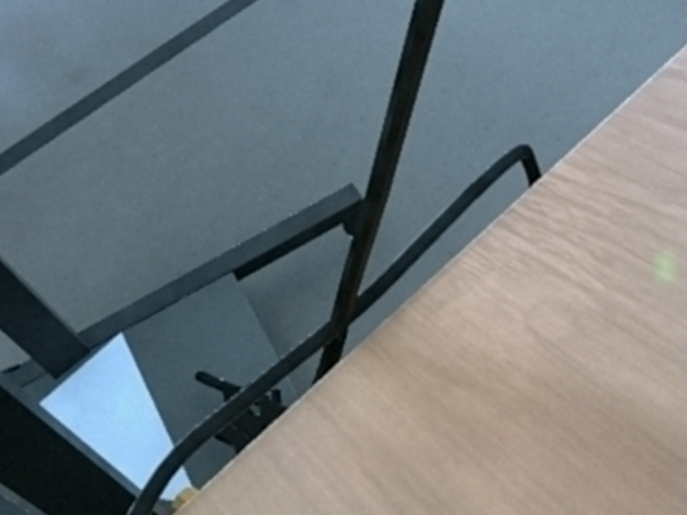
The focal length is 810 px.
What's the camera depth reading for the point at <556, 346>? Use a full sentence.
The distance from the camera to the point at <556, 346> is 6.4 in.
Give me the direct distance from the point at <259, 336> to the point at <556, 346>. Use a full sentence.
The distance separating the point at <259, 336> and the point at <556, 346> is roughly 39.6 in.
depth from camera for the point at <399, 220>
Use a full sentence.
Judging by eye, the point at <399, 220> is 52.0 in from the camera.
